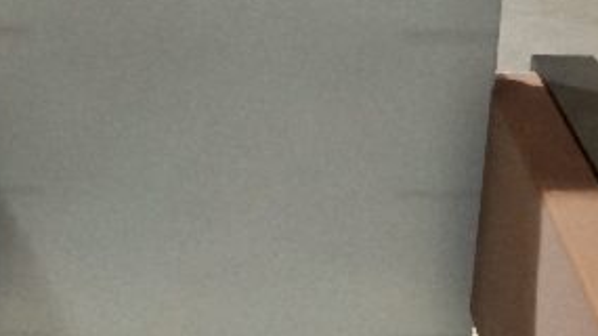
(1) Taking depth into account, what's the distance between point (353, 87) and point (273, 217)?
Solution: Approximately 0.010 m
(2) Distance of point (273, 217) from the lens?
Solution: Approximately 0.082 m
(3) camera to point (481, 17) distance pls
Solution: Approximately 0.077 m
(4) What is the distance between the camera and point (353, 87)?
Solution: Approximately 0.079 m
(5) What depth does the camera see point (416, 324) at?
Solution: Approximately 0.086 m
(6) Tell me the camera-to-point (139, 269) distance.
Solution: Approximately 0.084 m
